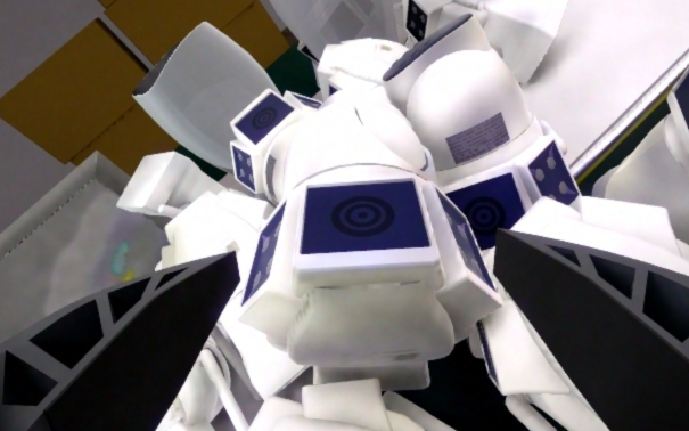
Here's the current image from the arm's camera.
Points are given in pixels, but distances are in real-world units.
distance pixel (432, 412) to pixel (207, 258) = 264 mm
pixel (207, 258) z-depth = 117 mm
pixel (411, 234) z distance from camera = 152 mm
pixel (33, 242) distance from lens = 524 mm
